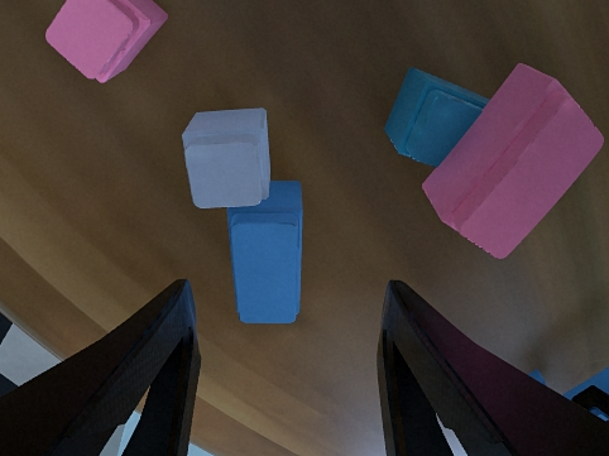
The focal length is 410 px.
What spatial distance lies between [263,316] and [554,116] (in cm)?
9.5

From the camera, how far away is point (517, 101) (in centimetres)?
7.8

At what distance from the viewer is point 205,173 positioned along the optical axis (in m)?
0.094

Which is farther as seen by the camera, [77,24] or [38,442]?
[77,24]

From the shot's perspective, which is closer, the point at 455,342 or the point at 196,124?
the point at 455,342

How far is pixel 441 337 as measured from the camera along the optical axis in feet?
0.231

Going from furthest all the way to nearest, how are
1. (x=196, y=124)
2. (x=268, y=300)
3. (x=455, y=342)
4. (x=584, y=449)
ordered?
(x=268, y=300) > (x=196, y=124) > (x=455, y=342) > (x=584, y=449)

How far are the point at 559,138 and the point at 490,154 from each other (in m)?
0.015

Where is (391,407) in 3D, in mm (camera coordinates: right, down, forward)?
(20, 41, 86)

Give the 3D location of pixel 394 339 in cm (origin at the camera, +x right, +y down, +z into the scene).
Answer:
(2.0, 2.4, 8.6)

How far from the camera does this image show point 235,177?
0.313 feet

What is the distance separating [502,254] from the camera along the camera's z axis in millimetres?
87

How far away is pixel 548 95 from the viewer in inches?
2.77

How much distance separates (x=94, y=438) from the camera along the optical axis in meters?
0.048

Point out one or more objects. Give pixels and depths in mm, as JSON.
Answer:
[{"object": "small pink toy block", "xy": [115, 4], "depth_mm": 72}, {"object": "turquoise toy block", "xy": [432, 129], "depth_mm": 90}, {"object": "blue toy block", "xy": [269, 245], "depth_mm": 107}]

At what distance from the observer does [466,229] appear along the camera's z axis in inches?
3.23

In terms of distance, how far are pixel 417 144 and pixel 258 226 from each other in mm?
44

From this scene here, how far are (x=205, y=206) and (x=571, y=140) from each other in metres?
0.086
